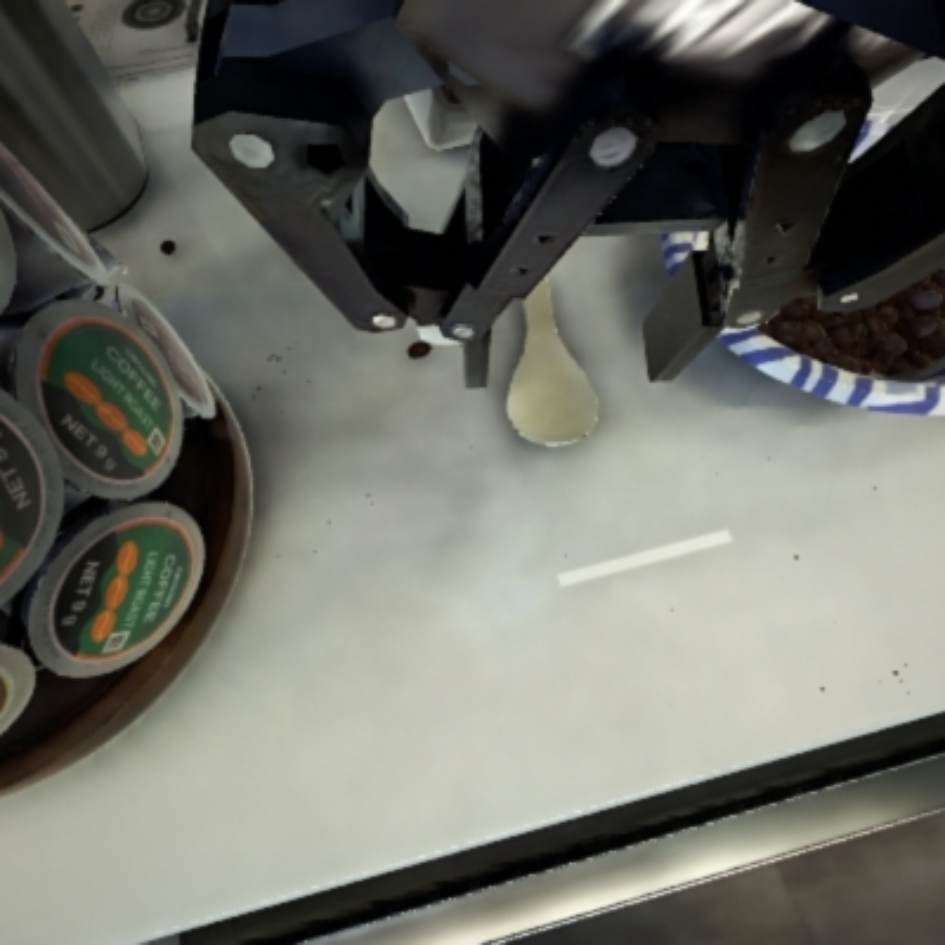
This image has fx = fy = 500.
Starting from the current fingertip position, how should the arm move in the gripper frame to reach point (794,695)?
Right 7.6 cm, down 10.9 cm, forward 3.0 cm.
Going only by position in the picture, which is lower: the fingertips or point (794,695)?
Point (794,695).
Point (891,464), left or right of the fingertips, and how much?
Right 13.5 cm.
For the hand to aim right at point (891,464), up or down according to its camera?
Down.
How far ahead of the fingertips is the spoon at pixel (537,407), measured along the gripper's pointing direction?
4.8 cm.
